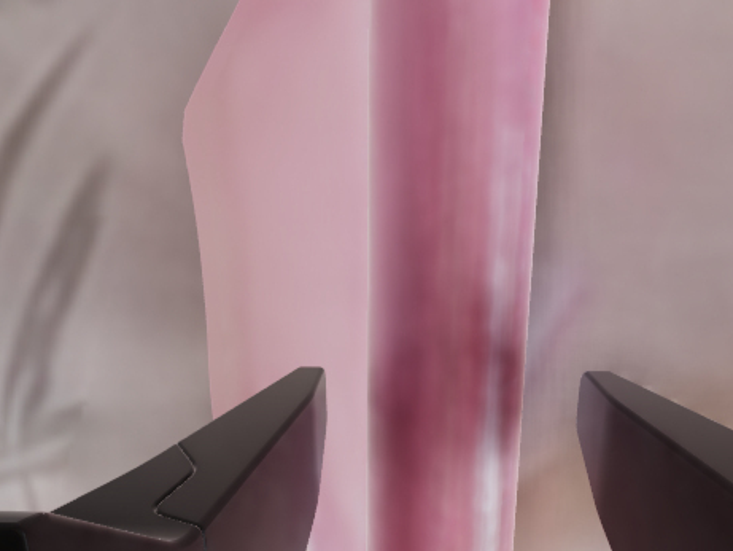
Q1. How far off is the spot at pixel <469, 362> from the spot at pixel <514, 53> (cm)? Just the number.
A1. 4.1

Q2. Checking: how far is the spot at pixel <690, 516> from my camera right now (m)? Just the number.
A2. 0.072

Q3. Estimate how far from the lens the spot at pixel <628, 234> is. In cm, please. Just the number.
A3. 11.3

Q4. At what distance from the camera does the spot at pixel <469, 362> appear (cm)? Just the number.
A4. 9.5

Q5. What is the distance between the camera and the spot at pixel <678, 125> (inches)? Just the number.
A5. 4.3

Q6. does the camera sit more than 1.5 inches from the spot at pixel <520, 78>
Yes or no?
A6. Yes.

